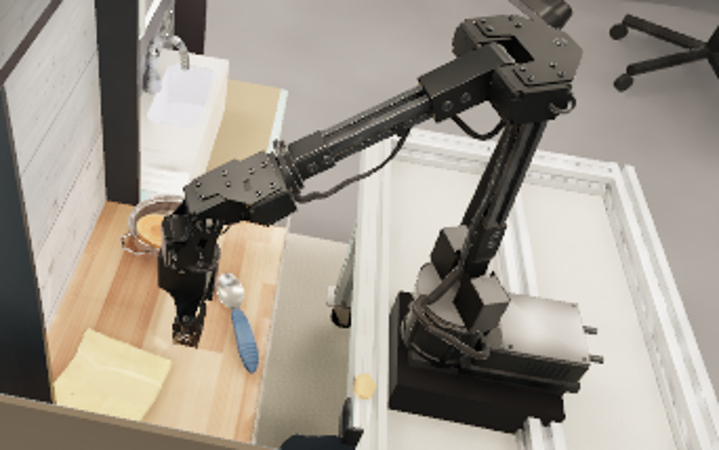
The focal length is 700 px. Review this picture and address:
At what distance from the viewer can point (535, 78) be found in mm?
538

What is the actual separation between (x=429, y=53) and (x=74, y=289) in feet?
5.98

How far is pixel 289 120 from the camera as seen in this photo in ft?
6.51

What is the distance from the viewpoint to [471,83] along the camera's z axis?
0.55 meters

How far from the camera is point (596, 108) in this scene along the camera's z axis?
7.728 feet

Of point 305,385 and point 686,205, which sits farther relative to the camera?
point 686,205

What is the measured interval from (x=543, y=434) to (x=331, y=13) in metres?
1.93

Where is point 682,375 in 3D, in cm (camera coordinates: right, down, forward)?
(38.1, 18.5, 92.0)

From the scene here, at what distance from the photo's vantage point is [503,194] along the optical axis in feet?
2.21

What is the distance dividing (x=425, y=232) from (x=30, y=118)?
62.4cm

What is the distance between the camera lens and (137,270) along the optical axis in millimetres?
826

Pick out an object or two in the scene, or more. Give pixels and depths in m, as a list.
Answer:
- spoon [234, 297]: 0.827 m

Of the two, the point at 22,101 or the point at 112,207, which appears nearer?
the point at 22,101

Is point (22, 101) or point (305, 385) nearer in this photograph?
point (22, 101)

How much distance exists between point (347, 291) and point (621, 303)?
53.4 cm

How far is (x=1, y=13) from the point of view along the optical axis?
0.49 m

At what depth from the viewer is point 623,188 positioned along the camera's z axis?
117.8cm

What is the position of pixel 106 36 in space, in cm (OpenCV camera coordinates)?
(-27.6, -20.3, 73.6)
